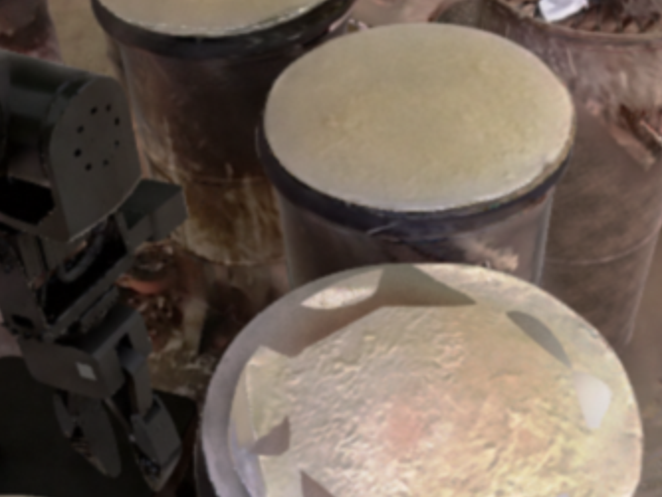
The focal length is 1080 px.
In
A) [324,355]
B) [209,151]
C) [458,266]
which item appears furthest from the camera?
[209,151]

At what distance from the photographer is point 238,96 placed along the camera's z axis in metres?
1.609

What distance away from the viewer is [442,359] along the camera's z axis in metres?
1.071

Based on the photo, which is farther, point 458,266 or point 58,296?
point 458,266

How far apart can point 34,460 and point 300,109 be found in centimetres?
68.5

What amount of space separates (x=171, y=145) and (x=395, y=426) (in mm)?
844

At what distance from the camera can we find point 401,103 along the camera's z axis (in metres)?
1.364

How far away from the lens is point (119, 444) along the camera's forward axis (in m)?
1.639

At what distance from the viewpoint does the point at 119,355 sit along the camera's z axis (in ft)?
2.637

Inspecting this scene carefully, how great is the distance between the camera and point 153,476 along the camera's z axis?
86.2cm

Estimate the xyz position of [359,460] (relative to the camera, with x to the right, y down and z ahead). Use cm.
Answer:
(2.6, 19.4, 98.9)

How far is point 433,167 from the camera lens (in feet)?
4.187

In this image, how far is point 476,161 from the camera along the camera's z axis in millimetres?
1281

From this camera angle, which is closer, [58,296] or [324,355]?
[58,296]

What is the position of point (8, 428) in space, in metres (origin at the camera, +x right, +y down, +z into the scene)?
(-0.491, 0.275, 1.670)

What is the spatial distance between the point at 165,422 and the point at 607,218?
1070 mm

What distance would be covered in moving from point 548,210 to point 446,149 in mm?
183
